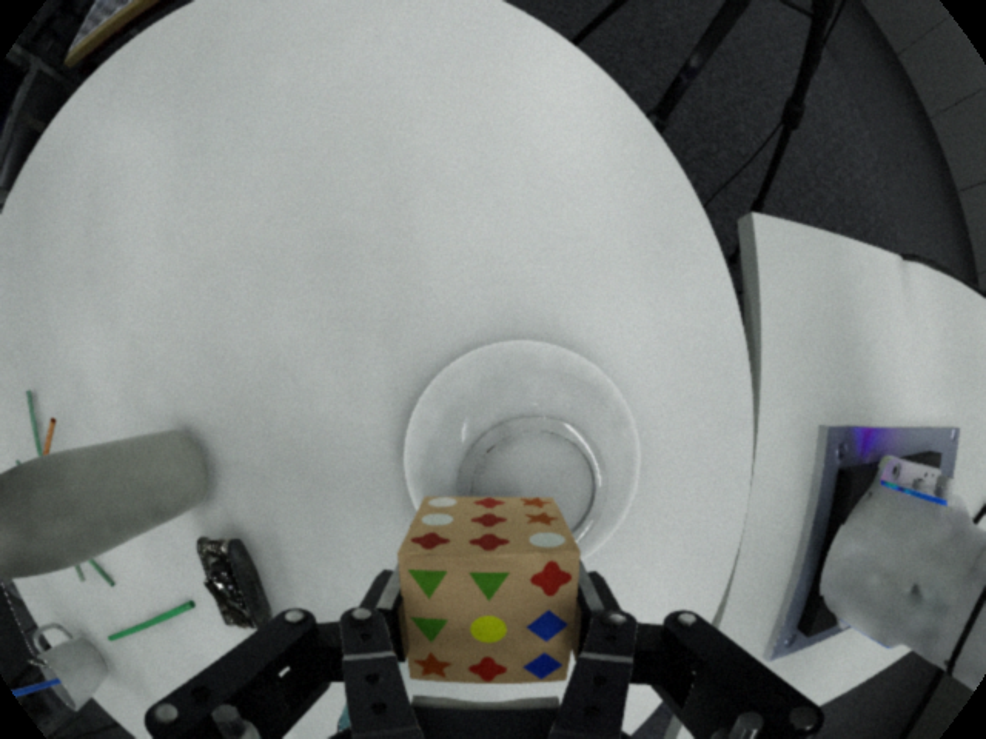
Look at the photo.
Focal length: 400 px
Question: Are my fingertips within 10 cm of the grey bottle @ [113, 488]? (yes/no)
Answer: No

